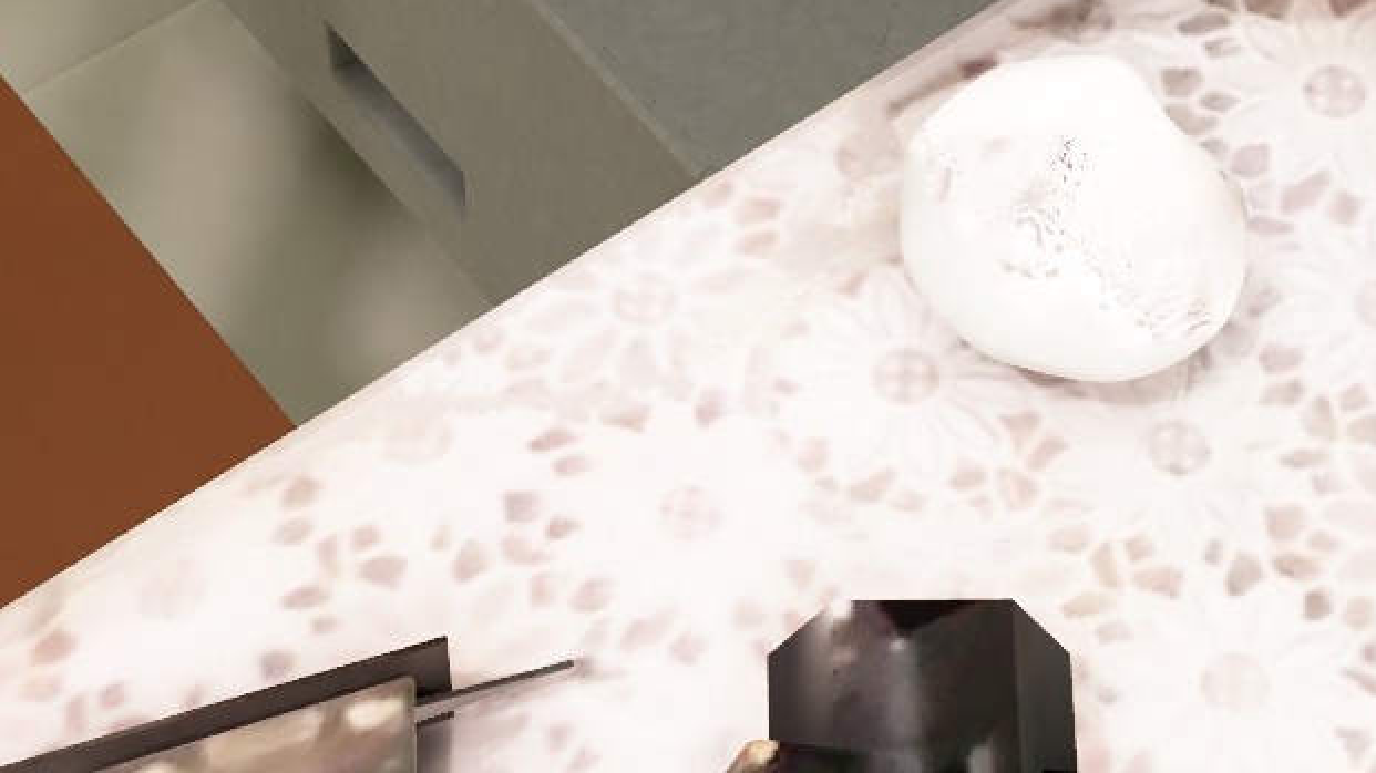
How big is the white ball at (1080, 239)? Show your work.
Real span ≈ 4.7 cm
Edges: (948, 101), (1190, 354)
Span in the image = √((1190 - 948)² + (354 - 101)²) = 350 px
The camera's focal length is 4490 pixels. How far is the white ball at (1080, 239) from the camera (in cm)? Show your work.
Distance = focal length × real span / span in the image = 4490 × 4.7 / 350 = 60.3 cm
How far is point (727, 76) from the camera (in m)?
1.286
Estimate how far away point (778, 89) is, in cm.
128.2
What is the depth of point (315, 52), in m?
1.482
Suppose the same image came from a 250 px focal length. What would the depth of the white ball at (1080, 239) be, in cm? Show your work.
Distance = focal length × real span / span in the image = 250 × 4.7 / 350 = 3.4 cm
